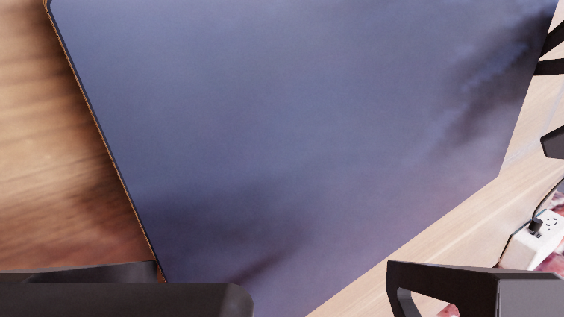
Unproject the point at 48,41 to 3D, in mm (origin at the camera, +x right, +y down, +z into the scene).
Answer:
(-78, -39, 122)

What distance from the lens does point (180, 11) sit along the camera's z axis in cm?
10.9

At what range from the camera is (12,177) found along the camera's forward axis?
134 mm

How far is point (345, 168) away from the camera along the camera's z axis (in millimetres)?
193

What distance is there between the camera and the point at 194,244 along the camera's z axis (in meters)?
0.154

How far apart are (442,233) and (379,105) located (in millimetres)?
302

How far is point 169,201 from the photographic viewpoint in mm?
137

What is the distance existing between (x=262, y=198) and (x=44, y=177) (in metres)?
0.088

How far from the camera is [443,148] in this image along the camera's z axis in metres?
0.248

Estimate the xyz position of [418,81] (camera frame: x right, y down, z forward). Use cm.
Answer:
(7.3, -4.1, 19.6)

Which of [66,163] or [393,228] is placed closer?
[66,163]

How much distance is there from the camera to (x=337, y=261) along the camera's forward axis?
0.766 ft

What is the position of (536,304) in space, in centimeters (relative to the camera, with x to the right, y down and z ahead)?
(5.9, 3.4, 8.4)

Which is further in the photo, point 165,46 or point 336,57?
point 336,57

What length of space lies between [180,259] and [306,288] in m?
0.101

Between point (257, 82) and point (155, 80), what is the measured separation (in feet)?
0.124

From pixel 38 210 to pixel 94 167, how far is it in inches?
1.04

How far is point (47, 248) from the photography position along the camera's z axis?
0.153 metres

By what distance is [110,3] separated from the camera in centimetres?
9.7

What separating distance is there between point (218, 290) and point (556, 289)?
0.253 feet

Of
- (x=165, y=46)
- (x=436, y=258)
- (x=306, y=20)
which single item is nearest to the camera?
(x=165, y=46)

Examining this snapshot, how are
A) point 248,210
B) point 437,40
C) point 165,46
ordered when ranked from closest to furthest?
point 165,46, point 248,210, point 437,40

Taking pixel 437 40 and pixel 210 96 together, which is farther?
pixel 437 40
